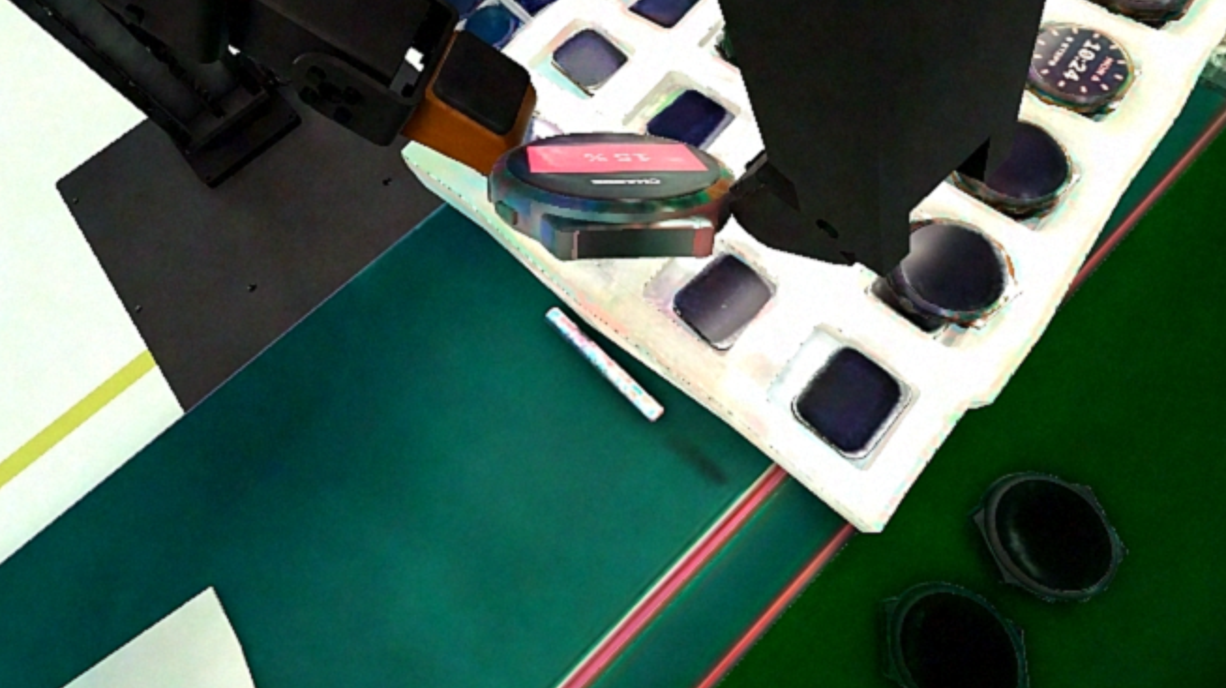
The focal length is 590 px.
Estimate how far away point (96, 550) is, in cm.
33.0
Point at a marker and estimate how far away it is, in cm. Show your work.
Position in the image: (623, 381)
Edges: (548, 311), (657, 416)
Size in pixels = √((657 − 548)² + (416 − 311)²) = 151 px
Physical size ≈ 8.3 cm
Distance = focal length × physical size ÷ size in pixels = 590 × 8.3 ÷ 151 = 32.4 cm
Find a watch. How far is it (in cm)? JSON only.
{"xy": [537, 190], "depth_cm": 11.6}
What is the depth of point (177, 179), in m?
0.88
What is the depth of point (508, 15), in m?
0.58
